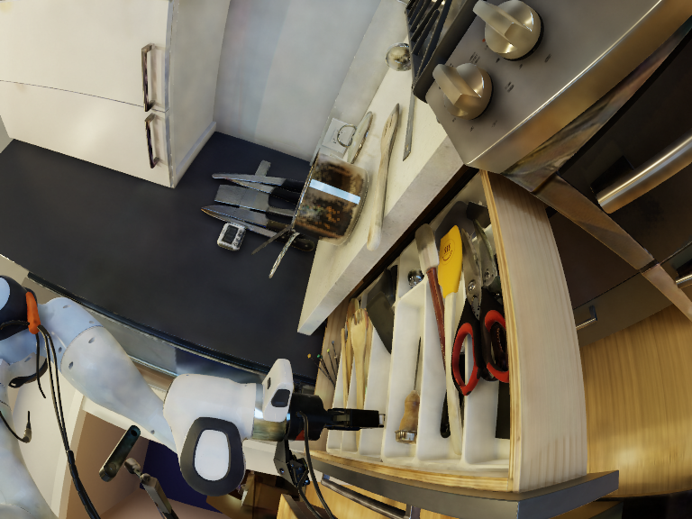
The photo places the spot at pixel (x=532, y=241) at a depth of 0.294 m.
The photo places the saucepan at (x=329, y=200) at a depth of 0.517 m.
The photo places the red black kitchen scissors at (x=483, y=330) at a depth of 0.309 m.
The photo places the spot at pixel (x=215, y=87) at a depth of 0.922 m.
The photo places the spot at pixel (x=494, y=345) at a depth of 0.306 m.
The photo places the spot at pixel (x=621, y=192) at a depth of 0.205 m.
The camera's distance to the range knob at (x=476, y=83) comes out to 0.210 m.
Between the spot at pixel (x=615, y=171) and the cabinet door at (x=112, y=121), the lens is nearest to the spot at pixel (x=615, y=171).
